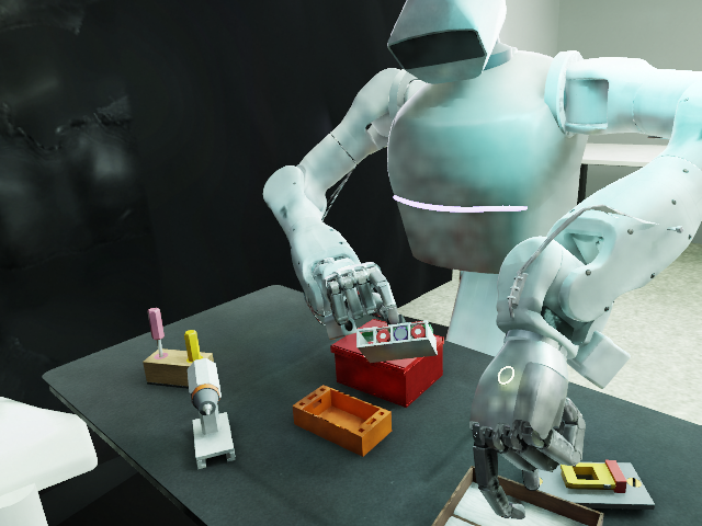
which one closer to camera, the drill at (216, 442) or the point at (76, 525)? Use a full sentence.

The drill at (216, 442) and the point at (76, 525) differ in depth, and the closer of them is the drill at (216, 442).

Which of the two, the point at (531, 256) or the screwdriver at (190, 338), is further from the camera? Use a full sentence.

Between the point at (531, 256) and the screwdriver at (190, 338), the object deeper in the scene is the screwdriver at (190, 338).

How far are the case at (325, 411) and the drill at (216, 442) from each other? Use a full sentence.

The 3D distance between the case at (325, 411) and the drill at (216, 442) comes to 18.2 cm.

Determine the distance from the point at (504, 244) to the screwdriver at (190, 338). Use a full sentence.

The Euclidean distance from the point at (504, 244) to the screwdriver at (190, 338) measures 58.6 cm.

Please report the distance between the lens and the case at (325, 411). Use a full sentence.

The camera is separated from the case at (325, 411) by 88.9 cm.

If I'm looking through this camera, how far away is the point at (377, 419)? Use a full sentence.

From the viewpoint of this photo, the point at (377, 419) is 80.7 cm away.

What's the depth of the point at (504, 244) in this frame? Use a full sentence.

Looking through the camera, the point at (504, 244) is about 95.5 cm away.

